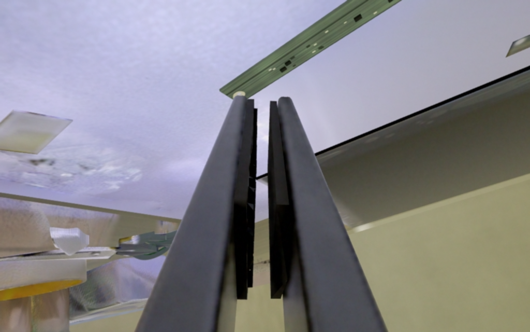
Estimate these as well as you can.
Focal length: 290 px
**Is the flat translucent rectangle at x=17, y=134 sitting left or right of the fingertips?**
left

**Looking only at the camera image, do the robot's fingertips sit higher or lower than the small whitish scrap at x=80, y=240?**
higher

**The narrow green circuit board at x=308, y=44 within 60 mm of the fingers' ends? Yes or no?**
yes

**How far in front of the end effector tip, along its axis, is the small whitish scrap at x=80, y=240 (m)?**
around 0.068 m

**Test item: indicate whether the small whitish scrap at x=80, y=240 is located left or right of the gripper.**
left

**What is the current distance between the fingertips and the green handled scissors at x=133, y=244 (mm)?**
around 209 mm

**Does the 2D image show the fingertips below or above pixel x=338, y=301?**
above

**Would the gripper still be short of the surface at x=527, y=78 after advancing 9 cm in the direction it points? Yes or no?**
no

